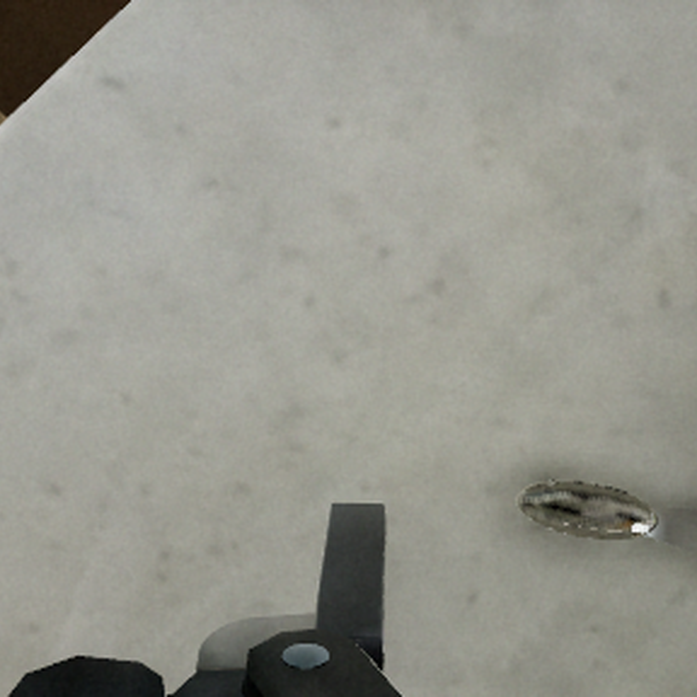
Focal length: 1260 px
jaw alignment to pixel 78,611: left by 9.4 centimeters, down by 5.1 centimeters
pixel 78,611 ahead of fingertips along the gripper's pointing direction: 8.1 centimeters
pixel 260,444 separation from fingertips: 10.0 centimeters
fingertips to pixel 47,366 along approach axis: 7.9 centimeters
pixel 47,366 left/right of gripper: left
